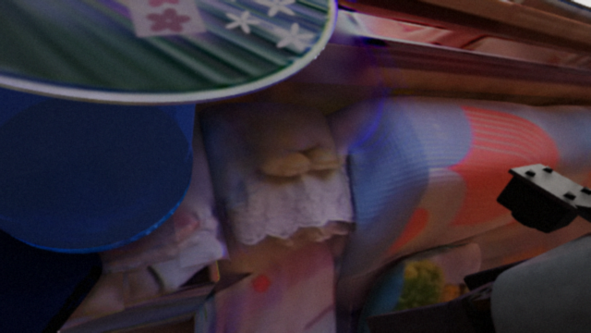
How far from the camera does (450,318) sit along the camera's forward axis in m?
0.118

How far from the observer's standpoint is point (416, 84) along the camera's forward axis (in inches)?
22.52

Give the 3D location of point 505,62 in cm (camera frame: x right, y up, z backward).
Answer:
(45.6, 22.5, -61.3)

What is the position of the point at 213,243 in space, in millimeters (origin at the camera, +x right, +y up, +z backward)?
(-107, -101, -370)

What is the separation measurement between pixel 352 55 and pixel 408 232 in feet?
1.199

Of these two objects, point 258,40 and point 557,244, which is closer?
point 258,40

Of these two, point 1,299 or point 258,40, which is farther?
point 1,299

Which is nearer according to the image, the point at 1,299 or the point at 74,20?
the point at 74,20

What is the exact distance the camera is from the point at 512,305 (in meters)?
0.078

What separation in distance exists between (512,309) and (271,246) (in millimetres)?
388

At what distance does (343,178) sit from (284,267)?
19.0 centimetres

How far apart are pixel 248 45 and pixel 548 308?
0.489 feet

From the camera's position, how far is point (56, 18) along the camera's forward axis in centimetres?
11.1

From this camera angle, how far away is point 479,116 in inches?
25.00

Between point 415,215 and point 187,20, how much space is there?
52.3cm

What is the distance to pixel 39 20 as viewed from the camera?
107 mm

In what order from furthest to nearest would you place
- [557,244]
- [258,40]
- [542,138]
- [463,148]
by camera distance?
[557,244] > [542,138] > [463,148] > [258,40]

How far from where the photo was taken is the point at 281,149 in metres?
0.470

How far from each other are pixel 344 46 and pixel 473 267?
2.337ft

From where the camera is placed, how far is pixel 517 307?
3.02 inches

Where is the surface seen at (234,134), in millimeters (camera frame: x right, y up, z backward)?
(-98, 51, -449)

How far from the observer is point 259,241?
1.415 feet

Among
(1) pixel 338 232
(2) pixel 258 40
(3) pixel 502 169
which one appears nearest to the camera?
(2) pixel 258 40
